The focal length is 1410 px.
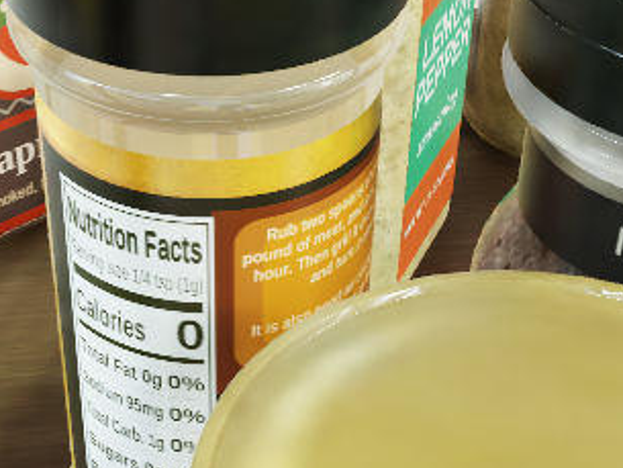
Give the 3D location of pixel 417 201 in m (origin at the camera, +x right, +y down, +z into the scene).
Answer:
(0.023, -0.007, 0.304)

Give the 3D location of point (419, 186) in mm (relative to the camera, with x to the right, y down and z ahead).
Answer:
(23, -10, 302)

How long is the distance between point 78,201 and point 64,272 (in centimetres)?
1.7

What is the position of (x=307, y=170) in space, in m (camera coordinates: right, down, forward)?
(-0.001, -0.008, 0.186)

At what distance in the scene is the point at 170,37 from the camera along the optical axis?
0.166 metres

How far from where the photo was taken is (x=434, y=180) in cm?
31.4

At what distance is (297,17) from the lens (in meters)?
0.167

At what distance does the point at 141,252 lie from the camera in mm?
190

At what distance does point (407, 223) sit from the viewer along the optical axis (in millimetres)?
301

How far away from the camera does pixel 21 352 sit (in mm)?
302

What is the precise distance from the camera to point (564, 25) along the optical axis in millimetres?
169

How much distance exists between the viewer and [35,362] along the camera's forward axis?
299 mm

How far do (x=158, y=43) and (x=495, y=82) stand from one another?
0.675 ft

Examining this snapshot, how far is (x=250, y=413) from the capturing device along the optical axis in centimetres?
14.1

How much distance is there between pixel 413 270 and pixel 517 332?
16.8 cm
